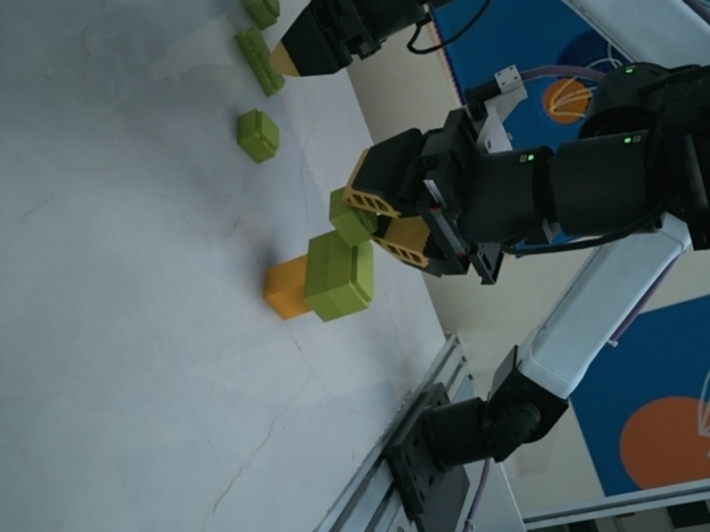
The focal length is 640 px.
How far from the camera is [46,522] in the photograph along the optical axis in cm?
27.0

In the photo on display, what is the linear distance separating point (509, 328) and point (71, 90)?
0.729 m

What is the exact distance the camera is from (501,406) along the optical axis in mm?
612

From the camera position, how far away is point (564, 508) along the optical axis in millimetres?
965

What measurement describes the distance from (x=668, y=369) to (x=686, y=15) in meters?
0.550

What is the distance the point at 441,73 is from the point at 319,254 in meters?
0.535

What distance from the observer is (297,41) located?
55.3 centimetres

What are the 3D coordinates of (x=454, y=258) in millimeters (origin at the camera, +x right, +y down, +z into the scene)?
(65, -5, 414)

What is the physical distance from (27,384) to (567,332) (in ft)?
1.496

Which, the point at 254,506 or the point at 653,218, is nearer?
the point at 653,218

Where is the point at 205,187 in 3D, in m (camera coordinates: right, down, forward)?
(-0.110, -0.058, 0.469)

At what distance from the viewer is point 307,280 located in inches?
18.79

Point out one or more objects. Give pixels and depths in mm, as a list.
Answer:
- orange toy brick [286, 283]: 488 mm
- small green toy brick [349, 223]: 452 mm
- long green toy brick [260, 54]: 606 mm

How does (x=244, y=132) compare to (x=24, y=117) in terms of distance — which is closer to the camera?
(x=24, y=117)

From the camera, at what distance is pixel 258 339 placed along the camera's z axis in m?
0.467

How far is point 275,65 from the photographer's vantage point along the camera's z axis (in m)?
0.585

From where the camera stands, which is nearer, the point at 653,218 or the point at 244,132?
the point at 653,218

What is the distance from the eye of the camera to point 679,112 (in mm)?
313
